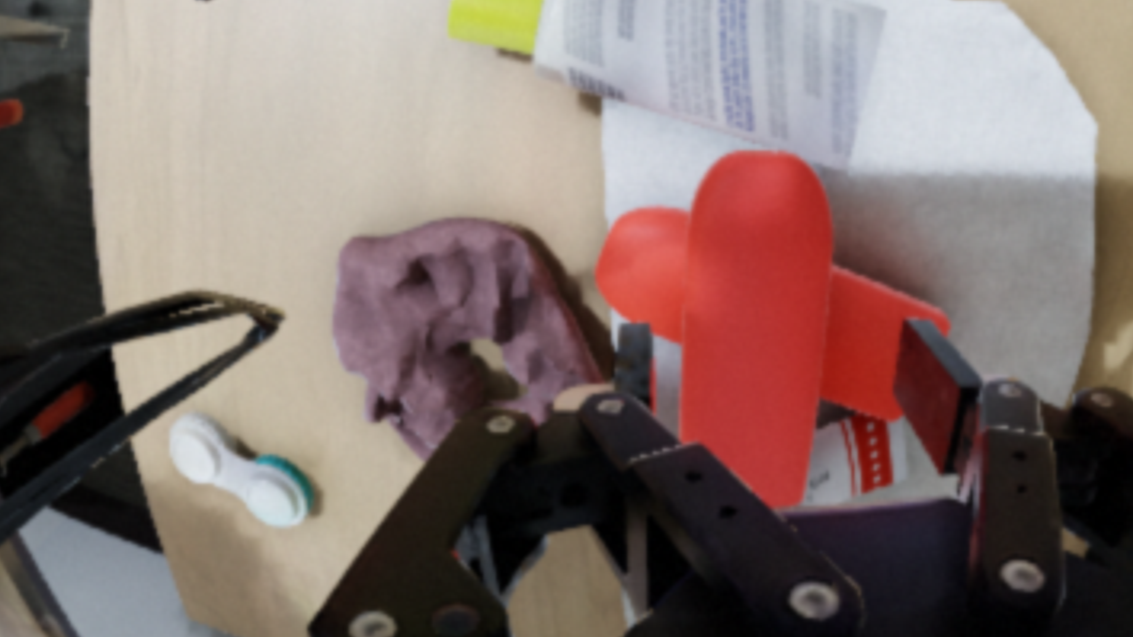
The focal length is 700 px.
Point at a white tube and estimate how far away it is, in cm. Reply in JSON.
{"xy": [756, 65], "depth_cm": 18.9}
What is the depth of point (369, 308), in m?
0.205
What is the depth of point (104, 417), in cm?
52.9
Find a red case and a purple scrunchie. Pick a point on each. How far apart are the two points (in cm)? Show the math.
Red case: pixel (744, 203), depth ≈ 17.1 cm
Purple scrunchie: pixel (388, 286), depth ≈ 19.7 cm
Offset across the image ≈ 10.5 cm
Depth offset = 19.7 − 17.1 = 2.6 cm
Distance = √(offset across the image² + depth offset²) = √(10.5² + 2.6²) = 10.8 cm
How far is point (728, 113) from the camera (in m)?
0.193
